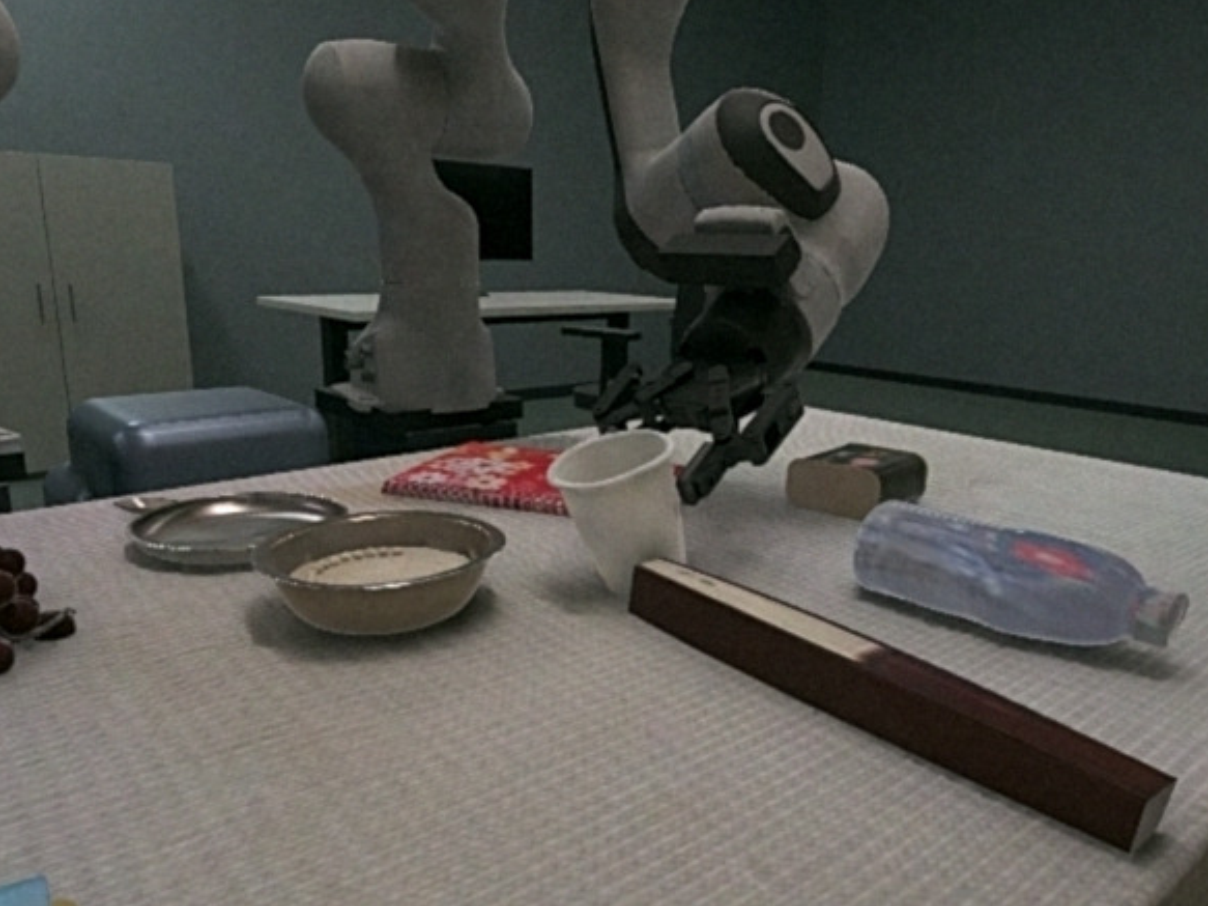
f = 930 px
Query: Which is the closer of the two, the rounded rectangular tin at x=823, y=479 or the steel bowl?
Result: I'd say the steel bowl.
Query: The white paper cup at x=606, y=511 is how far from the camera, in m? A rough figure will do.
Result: Close to 0.53 metres.
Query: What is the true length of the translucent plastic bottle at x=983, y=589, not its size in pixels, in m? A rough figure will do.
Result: It's about 0.16 metres long.
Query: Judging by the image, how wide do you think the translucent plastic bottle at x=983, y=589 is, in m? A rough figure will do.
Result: Just about 0.06 metres.
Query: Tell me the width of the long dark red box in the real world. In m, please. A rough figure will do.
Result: roughly 0.04 metres
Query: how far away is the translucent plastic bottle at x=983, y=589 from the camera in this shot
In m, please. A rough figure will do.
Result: About 0.51 metres from the camera.
